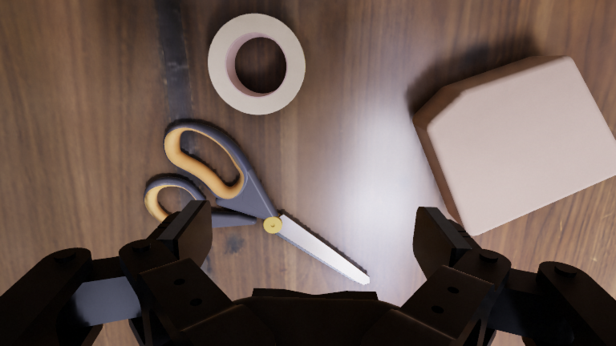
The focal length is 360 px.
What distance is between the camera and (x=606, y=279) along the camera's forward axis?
309mm

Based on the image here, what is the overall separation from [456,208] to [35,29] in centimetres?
32.2

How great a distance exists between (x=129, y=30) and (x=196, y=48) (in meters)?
0.05

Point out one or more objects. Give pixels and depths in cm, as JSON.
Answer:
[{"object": "light pink beige block", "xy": [527, 120], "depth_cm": 22.9}, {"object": "white tape roll", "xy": [220, 62], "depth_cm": 23.1}]

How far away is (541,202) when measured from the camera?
24.6cm

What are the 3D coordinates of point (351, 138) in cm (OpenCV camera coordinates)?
(3.3, -2.7, 27.4)

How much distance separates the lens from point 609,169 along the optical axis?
23.8cm

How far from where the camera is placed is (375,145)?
275mm

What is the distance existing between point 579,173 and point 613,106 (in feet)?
0.24

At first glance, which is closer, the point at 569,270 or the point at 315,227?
the point at 569,270

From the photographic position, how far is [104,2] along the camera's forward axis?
246 millimetres

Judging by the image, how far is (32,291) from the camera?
84 mm

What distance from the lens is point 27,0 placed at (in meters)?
0.25

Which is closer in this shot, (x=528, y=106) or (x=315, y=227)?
(x=528, y=106)

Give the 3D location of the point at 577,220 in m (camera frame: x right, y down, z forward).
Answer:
(0.220, 0.039, 0.293)

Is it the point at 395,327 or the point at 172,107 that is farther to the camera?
the point at 172,107

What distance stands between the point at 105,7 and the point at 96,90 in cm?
5.9

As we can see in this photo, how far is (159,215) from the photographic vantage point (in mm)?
283
